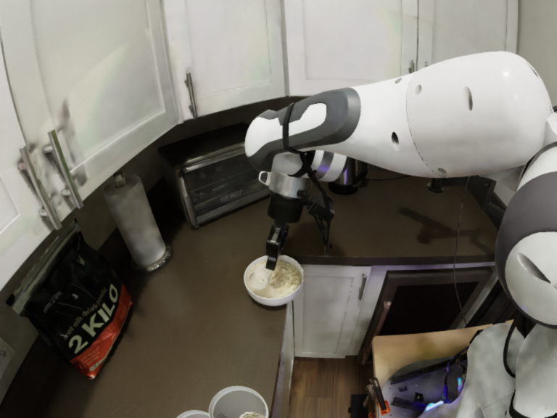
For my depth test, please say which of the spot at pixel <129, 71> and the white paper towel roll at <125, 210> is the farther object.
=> white paper towel roll at <125, 210>
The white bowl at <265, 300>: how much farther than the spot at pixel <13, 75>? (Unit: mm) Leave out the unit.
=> 453
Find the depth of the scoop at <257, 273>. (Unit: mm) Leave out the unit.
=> 664
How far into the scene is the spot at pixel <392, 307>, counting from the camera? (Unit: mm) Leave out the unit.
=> 1004
